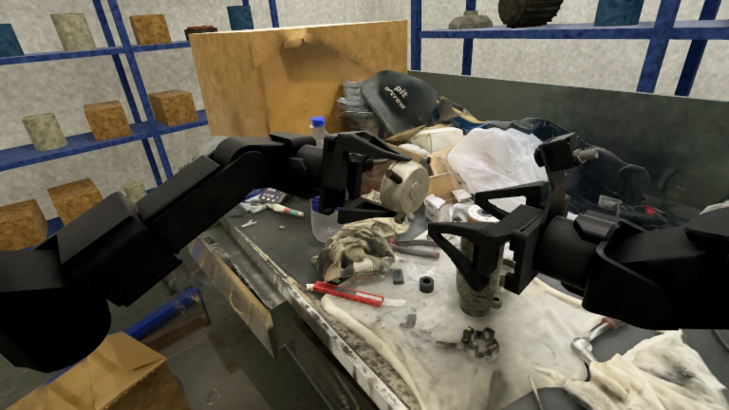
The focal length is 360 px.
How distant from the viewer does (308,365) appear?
72.3 centimetres

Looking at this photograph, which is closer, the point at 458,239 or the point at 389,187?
the point at 389,187

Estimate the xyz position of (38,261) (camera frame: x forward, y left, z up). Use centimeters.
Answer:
(38.3, 34.4, -6.0)

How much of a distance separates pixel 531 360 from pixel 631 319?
10.25 inches

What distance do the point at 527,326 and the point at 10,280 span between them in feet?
2.070

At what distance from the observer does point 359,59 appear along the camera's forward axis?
3.632 ft

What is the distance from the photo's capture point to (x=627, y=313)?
0.277 m

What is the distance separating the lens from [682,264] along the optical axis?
248 millimetres

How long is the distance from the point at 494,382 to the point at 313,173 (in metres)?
0.360

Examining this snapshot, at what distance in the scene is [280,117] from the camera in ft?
3.330

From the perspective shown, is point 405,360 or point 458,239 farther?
point 458,239

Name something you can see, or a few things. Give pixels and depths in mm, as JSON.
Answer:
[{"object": "dark brush holder", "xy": [474, 349], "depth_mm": 503}, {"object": "grey metal end cap", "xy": [405, 196], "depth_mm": 426}, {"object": "red utility knife", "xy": [359, 295], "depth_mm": 624}]

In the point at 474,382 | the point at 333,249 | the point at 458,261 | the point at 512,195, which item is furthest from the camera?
the point at 333,249

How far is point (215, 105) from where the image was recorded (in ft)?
3.934

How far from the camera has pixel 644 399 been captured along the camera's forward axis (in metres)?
0.406

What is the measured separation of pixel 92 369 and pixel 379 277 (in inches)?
38.09

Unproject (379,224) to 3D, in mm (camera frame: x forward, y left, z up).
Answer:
(762, -31, -41)

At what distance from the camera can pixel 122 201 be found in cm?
41.3
